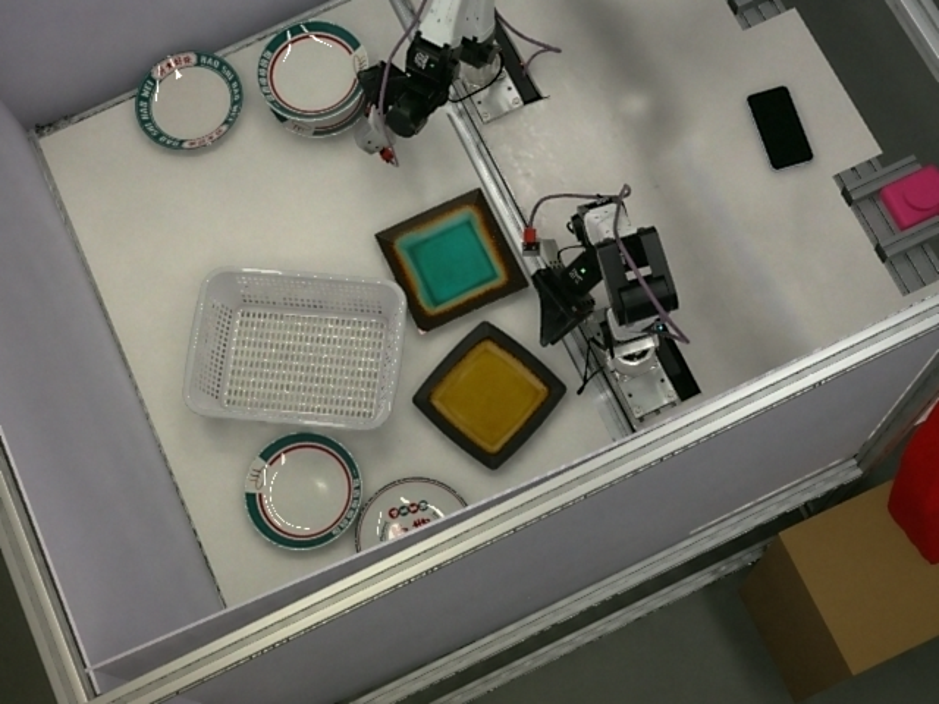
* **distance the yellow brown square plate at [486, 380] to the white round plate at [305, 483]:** 1 ft
